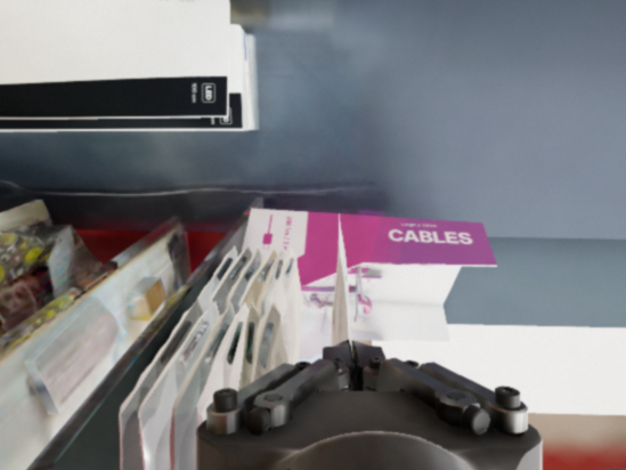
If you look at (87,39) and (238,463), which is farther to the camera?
(87,39)

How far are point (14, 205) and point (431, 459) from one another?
1.21 metres

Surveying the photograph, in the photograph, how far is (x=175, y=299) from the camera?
47.6cm

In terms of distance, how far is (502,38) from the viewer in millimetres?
835

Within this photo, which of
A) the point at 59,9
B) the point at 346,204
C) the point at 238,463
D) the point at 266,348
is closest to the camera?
the point at 238,463

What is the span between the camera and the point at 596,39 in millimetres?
824

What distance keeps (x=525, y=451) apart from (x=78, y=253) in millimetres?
1067

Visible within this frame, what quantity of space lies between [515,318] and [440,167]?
51.3cm

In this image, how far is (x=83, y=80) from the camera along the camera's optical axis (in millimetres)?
706

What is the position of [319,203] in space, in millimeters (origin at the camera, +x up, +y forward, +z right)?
(76, 973, 18)

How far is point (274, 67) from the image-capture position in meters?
0.88

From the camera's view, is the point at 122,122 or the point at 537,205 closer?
the point at 122,122

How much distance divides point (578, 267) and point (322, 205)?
711mm

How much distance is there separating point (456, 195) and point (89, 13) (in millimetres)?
809

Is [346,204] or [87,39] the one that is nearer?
[87,39]

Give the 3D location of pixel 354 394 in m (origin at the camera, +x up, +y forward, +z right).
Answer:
(-0.052, 0.133, 0.014)

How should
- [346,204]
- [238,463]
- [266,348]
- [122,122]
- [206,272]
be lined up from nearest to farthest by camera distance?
[238,463], [266,348], [206,272], [122,122], [346,204]

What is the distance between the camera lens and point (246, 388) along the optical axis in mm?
124

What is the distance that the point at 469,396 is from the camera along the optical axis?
0.377ft

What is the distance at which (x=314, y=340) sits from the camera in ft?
3.33

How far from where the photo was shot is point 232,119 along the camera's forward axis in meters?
0.83

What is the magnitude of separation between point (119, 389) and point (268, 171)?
2.218ft

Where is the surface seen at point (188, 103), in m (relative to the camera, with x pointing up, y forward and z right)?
(0.243, 0.746, -0.227)
